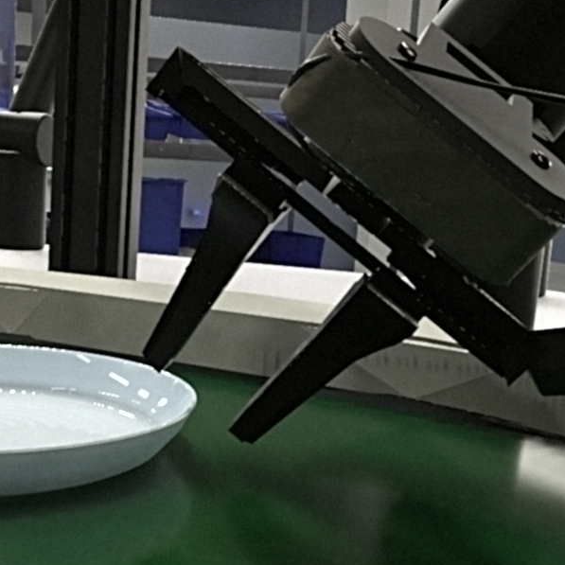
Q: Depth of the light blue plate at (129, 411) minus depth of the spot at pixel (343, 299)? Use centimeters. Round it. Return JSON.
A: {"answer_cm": 6}
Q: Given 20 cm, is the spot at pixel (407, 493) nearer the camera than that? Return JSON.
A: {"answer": false}
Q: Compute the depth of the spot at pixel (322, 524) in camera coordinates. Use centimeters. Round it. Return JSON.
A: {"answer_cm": 33}
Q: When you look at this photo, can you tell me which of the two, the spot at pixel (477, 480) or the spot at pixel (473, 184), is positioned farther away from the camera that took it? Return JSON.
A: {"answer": "spot at pixel (477, 480)"}
